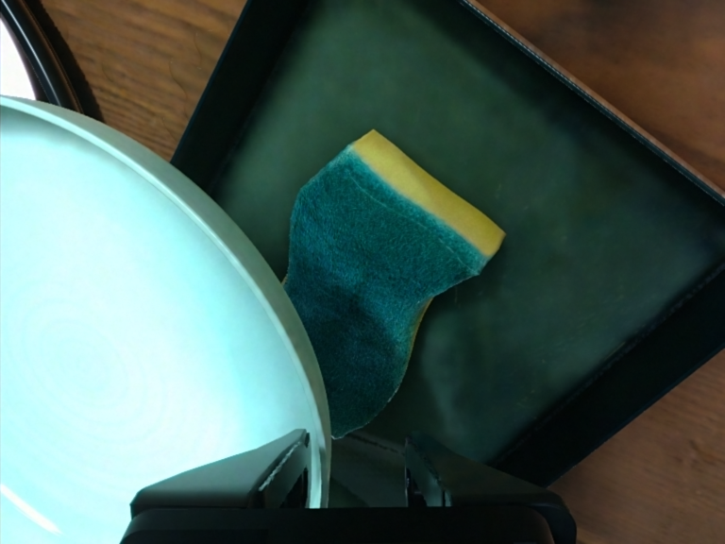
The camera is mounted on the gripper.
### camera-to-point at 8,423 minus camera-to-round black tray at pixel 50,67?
-1.6 inches

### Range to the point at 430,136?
10.9 inches

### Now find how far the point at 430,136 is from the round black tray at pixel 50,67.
6.3 inches

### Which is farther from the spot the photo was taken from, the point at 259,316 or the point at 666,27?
the point at 666,27

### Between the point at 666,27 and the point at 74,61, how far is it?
9.5 inches

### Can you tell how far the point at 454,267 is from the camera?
10.5 inches

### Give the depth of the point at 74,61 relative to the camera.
13.1 inches

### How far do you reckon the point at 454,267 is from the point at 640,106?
3.3 inches

